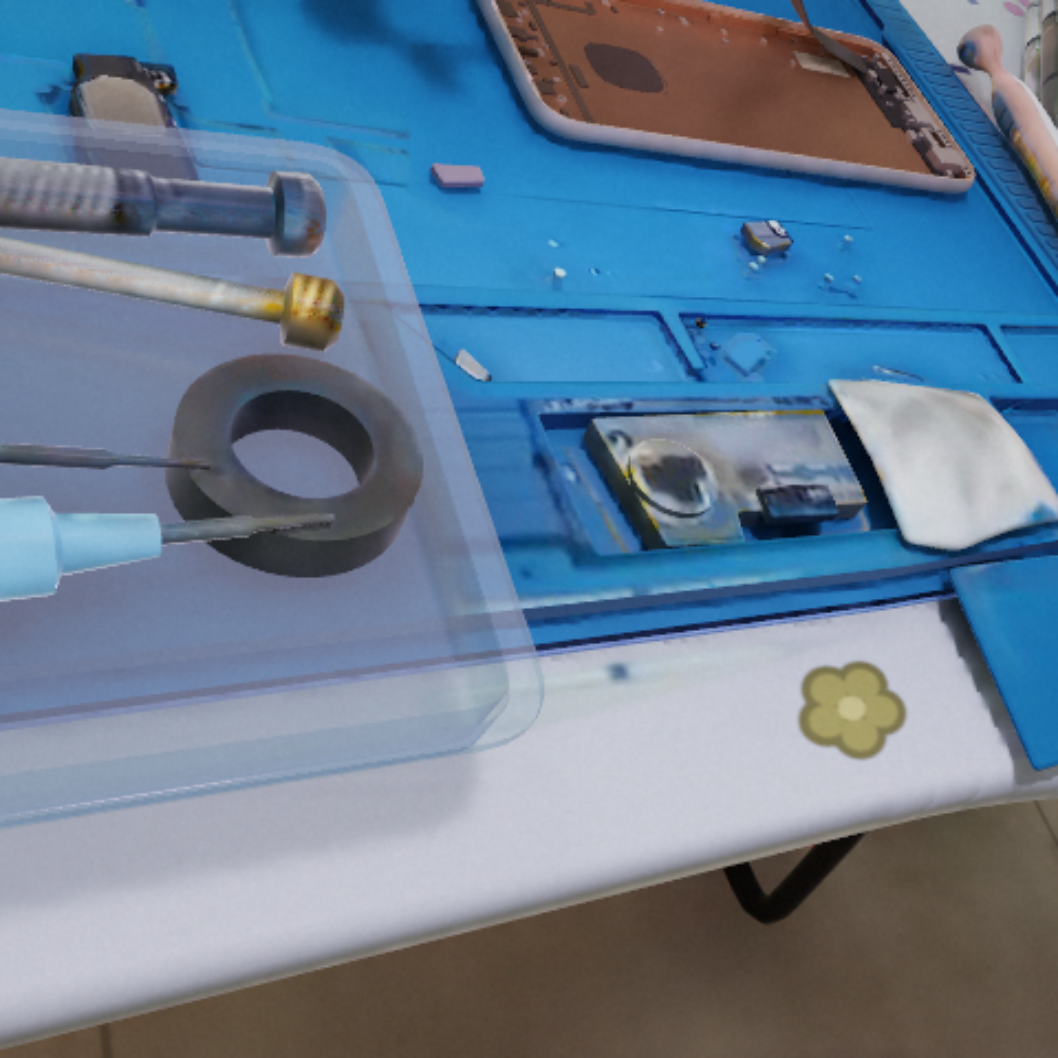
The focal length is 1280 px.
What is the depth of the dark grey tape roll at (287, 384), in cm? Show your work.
Actual span ≈ 3.7 cm
Edge pixels: (172, 436), (416, 497)
Span in the image = sqrt((416 - 172)^2 + (497 - 436)^2) = 252 px
Depth = focal length * actual span / span in the image = 1280 * 3.7 / 252 = 18.8 cm
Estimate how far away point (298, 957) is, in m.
0.182
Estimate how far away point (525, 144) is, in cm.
32.3
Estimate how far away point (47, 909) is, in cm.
16.8
